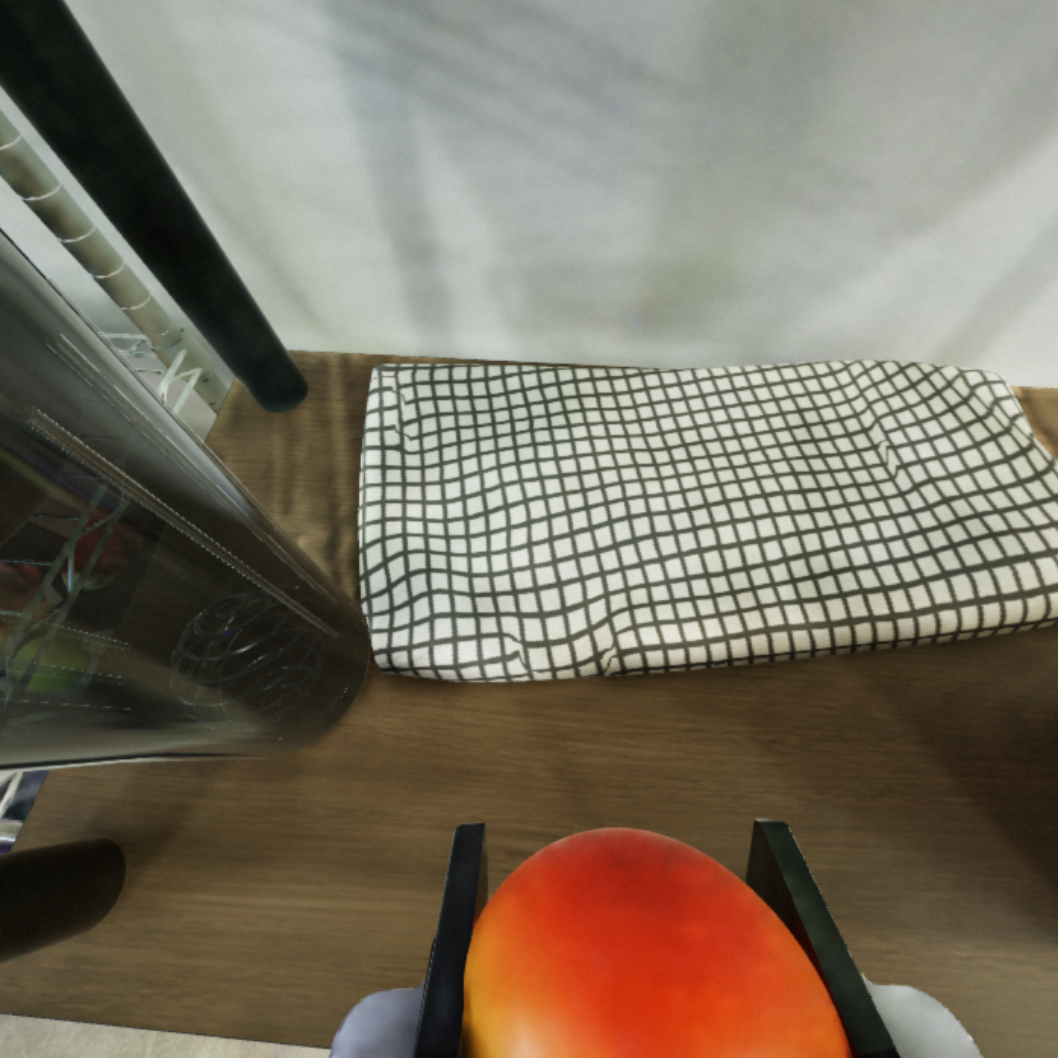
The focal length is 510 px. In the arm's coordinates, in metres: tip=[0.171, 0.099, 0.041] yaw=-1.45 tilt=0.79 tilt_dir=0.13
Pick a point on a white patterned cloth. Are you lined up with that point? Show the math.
White patterned cloth: pixel (585, 500)
Spot straight below the gripper: (587, 804)
Error right in the picture: about 0.004 m
Error up in the picture: about 0.124 m
Picture right, in the arm's axes = (cos(yaw), sin(yaw)) = (cos(-1.45), sin(-1.45)) = (0.121, -0.993)
Picture up, in the arm's axes = (-sin(yaw), cos(yaw)) = (0.993, 0.121)
Move = error right * picture right + error up * picture up = 0.004 * (0.121, -0.993) + 0.124 * (0.993, 0.121) = (0.124, 0.011) m
New position = tip + move = (0.171, 0.099) + (0.124, 0.011) = (0.295, 0.110) m
Distance to move = sqrt(0.124^2 + 0.011^2) = 0.124 m
Lined up (within 0.02 m)? 0.124 >= 0.02, so no
